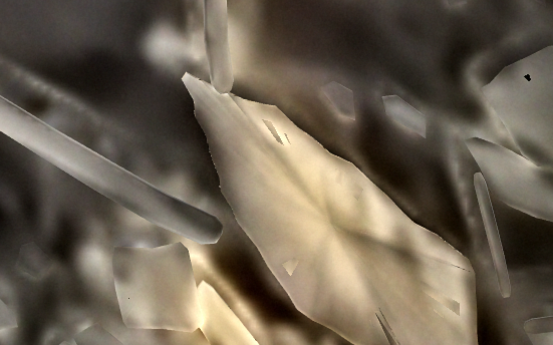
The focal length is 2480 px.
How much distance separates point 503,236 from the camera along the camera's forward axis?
0.431 metres

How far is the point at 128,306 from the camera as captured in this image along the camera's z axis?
425 millimetres

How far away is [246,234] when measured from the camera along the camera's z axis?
43.5 cm

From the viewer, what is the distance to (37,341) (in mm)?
431

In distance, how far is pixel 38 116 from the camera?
45.3 centimetres

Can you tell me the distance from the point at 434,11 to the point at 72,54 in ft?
0.220

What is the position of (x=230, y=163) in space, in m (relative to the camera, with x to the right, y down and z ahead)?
(-0.008, -0.002, 0.438)

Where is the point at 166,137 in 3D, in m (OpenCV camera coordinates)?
(-0.020, -0.006, 0.446)

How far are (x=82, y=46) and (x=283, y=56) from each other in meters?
0.038

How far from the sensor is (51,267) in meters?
0.436

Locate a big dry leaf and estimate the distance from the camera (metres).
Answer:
(320, 239), 0.432 metres

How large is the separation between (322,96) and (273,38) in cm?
1.6

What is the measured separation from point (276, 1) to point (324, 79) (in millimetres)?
20

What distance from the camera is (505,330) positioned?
16.71 inches

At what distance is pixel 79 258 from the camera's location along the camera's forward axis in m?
0.436
